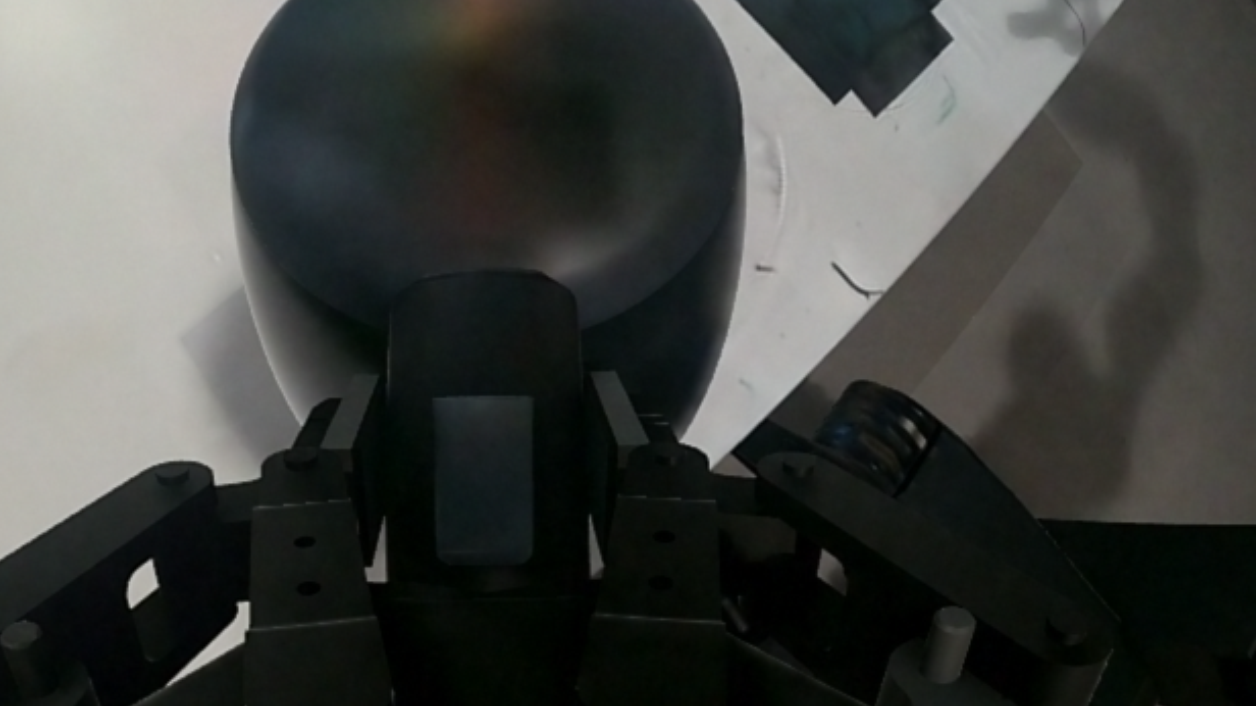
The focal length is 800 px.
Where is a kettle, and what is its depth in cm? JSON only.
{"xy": [441, 178], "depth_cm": 14.9}
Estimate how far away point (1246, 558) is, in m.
0.474
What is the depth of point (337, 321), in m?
0.159
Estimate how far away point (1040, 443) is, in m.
1.206
